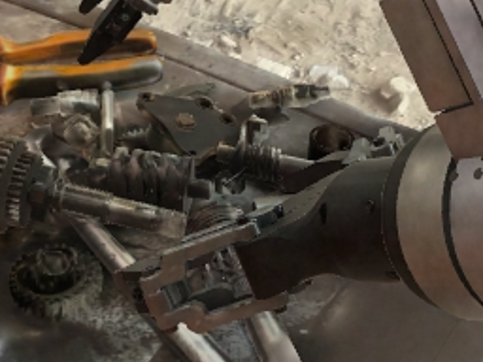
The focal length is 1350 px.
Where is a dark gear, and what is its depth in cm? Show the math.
Location: (55, 266)
Edge pixels: (9, 280), (103, 280)
Apparent span = 103 - 9 = 94 px
Real span ≈ 5.6 cm
Depth = focal length · real span / apparent span = 1350 · 5.6 / 94 = 80.4 cm
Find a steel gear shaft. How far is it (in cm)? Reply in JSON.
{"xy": [42, 193], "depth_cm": 82.4}
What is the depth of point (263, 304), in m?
0.54
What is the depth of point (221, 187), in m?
0.87
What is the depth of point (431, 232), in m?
0.45
